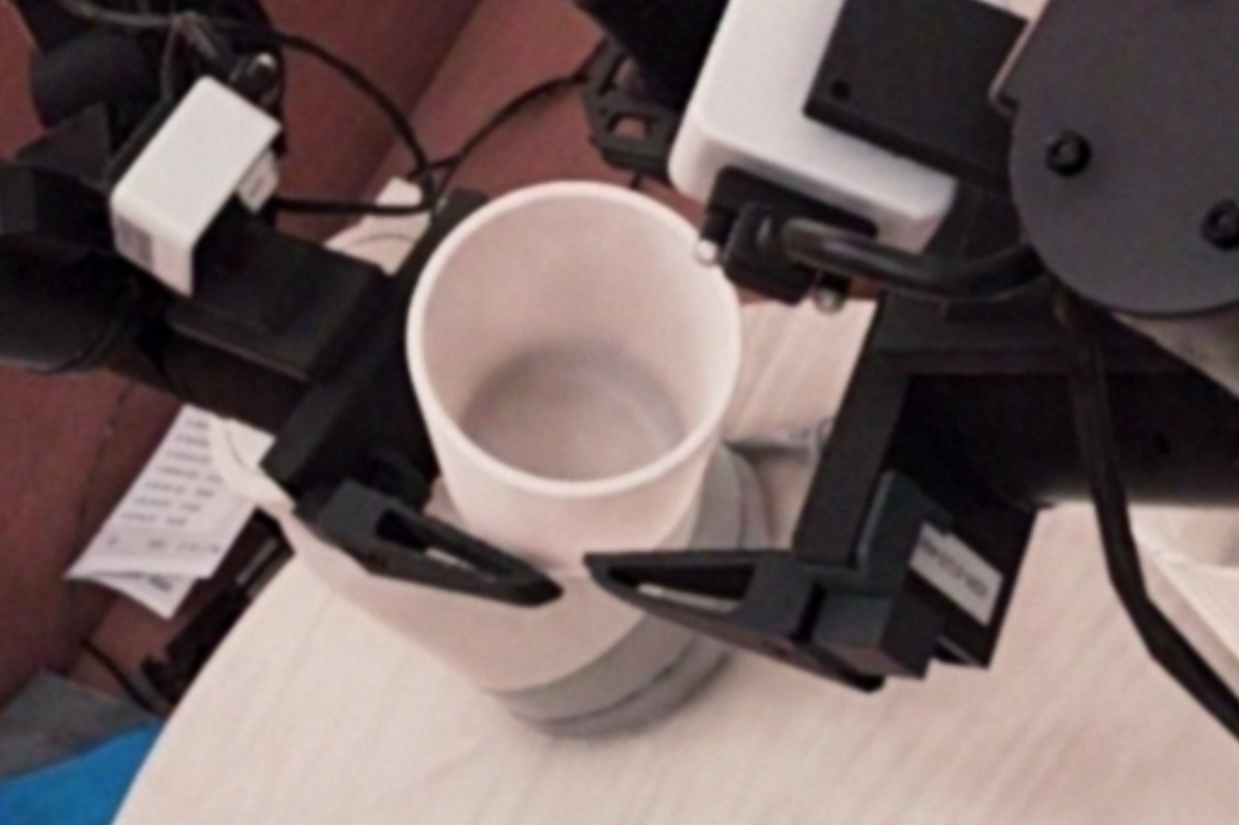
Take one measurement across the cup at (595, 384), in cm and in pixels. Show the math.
Real size ≈ 7.4 cm
Edge pixels: (413, 307), (716, 436)
Size in pixels = √((716 - 413)² + (436 - 307)²) = 329 px
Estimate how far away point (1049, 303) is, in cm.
31.0
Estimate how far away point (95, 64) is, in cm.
59.1
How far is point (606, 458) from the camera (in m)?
0.521
